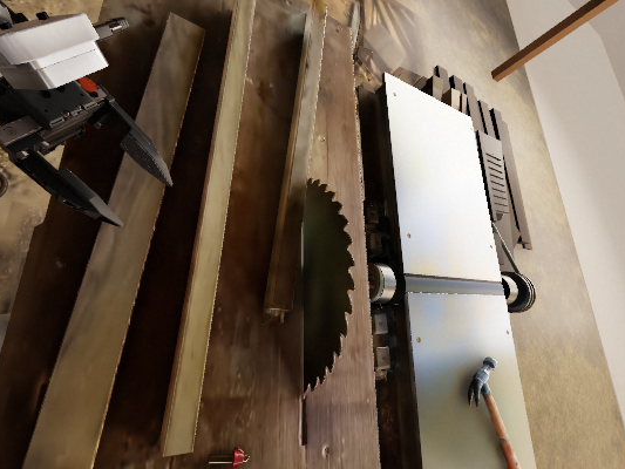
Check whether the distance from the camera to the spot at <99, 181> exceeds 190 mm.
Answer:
Yes.
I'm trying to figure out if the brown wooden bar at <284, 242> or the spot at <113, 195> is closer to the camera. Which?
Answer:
The spot at <113, 195> is in front.
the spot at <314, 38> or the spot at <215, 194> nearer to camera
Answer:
That's the spot at <215, 194>.
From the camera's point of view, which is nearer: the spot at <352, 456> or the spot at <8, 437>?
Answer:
The spot at <8, 437> is closer.
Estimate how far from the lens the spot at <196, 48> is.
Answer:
Somewhere near 481 mm.
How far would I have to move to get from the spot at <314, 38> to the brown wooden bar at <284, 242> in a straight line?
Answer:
Roughly 467 mm.
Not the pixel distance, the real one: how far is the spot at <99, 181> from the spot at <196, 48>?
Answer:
Looks like 271 mm.
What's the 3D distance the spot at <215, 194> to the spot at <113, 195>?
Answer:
Roughly 123 mm.
